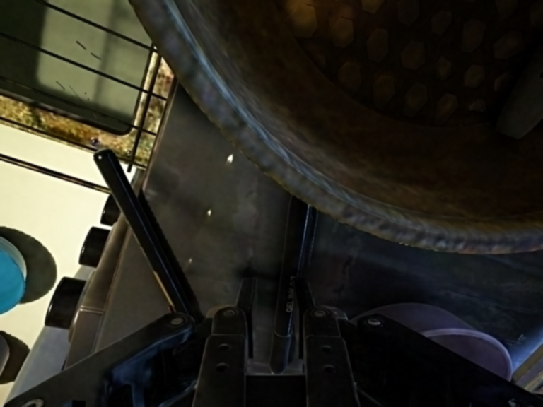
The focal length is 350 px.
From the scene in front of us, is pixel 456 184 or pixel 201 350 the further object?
pixel 456 184

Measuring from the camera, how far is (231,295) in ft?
0.60

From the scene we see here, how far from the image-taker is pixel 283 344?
0.19 metres

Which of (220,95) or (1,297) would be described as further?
(1,297)

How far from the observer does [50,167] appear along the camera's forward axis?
38.5cm

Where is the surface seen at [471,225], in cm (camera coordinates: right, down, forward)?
(6.7, 0.7, 11.6)

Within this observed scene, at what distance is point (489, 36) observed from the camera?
0.449ft

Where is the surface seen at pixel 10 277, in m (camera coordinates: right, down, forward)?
(-0.326, 0.092, 0.432)

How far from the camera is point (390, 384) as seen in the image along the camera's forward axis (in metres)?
0.12

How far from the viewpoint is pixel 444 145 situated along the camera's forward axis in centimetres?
15.2

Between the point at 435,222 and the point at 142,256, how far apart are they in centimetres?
12.7

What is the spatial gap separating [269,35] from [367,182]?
0.202 ft

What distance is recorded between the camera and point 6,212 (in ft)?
1.31

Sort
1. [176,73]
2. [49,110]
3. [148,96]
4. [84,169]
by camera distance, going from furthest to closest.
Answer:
[84,169] → [49,110] → [148,96] → [176,73]

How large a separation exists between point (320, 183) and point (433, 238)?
4.2 cm

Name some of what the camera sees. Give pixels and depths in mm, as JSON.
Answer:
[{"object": "wire rack", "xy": [100, 27], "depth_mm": 214}, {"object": "pen", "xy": [301, 213], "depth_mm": 155}, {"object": "long thin black rod", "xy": [123, 188], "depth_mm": 140}]

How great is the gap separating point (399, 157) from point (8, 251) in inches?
16.91

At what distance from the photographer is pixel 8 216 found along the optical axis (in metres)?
0.40
